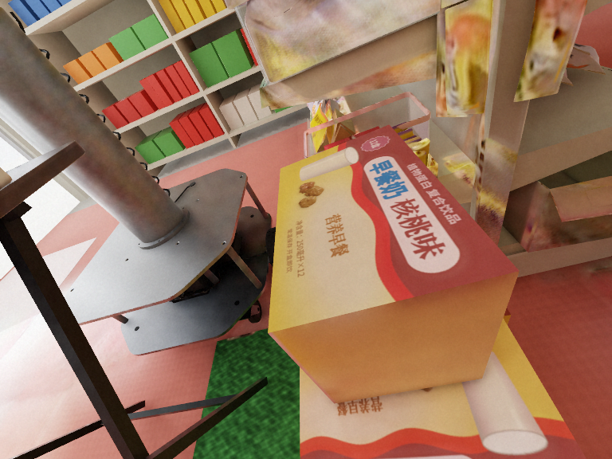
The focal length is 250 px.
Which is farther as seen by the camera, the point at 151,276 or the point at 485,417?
the point at 151,276

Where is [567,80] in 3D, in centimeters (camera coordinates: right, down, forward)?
(56.2, -32.1, 54.7)

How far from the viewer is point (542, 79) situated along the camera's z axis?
309 millimetres

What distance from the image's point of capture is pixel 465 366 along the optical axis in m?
0.256

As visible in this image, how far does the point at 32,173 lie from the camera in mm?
284

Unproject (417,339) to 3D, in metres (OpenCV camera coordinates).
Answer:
(0.093, 0.091, 0.212)

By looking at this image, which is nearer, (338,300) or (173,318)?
(338,300)

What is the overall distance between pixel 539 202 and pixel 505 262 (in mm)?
507

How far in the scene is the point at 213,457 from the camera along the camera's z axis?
66.4 centimetres

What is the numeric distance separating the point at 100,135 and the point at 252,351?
29.29 inches

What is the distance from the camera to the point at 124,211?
716 millimetres

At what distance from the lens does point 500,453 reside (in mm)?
242

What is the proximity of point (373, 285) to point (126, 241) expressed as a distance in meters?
0.975

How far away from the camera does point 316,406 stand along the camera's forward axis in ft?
1.067

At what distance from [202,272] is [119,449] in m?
0.338

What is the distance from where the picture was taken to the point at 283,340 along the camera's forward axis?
0.203 m

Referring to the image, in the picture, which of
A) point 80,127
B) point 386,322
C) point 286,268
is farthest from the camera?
point 80,127
